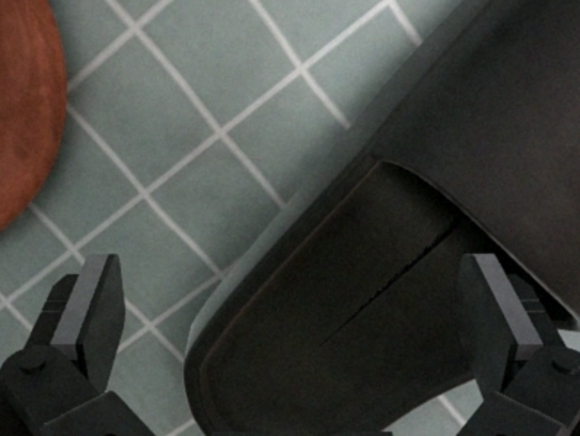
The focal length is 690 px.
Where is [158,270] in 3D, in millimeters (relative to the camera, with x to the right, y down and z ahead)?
(-53, 21, 279)

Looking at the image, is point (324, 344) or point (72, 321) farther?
point (324, 344)

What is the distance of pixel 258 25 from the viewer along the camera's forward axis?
0.798 ft

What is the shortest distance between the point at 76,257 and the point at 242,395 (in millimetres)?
86

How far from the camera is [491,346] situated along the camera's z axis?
0.151 metres

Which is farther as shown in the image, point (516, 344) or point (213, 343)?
point (213, 343)

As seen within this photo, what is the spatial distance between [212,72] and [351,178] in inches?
2.61

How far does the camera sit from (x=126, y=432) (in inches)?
4.30

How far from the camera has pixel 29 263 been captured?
0.276 meters

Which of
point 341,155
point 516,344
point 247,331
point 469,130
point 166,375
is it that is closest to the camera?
point 516,344

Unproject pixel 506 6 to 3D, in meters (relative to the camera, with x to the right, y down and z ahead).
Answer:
(0.065, -0.063, 0.209)

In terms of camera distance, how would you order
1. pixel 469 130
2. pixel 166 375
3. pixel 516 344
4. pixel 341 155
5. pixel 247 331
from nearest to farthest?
pixel 516 344 → pixel 469 130 → pixel 341 155 → pixel 247 331 → pixel 166 375

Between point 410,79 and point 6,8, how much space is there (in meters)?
0.138

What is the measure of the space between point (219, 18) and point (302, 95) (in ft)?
0.133

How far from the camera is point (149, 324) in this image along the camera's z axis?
11.36 inches

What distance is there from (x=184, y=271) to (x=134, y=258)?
0.021 m

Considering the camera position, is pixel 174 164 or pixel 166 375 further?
pixel 166 375

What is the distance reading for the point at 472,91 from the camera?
20.6cm

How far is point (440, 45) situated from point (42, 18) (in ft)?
0.438

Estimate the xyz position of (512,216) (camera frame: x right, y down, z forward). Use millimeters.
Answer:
(63, 0, 199)

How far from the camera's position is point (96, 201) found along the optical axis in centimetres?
26.7

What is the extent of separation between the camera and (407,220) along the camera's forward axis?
247 mm

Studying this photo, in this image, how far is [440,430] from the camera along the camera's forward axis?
31.4 centimetres
